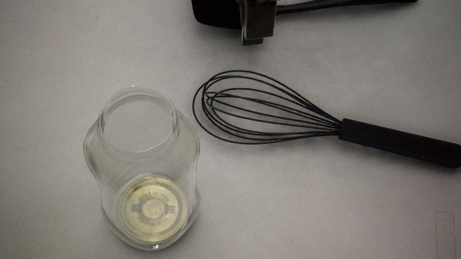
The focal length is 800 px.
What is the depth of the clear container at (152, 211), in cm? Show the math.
Physical size: about 8.3 cm
Edges: (96, 182), (199, 150)
Size in the image = sqrt((199 - 96)^2 + (182 - 150)^2) = 108 px
Distance from the camera = focal length * physical size / size in the image = 800 * 8.3 / 108 = 61.5 cm
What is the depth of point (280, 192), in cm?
75.4
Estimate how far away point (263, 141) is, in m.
0.780
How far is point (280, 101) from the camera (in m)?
0.802
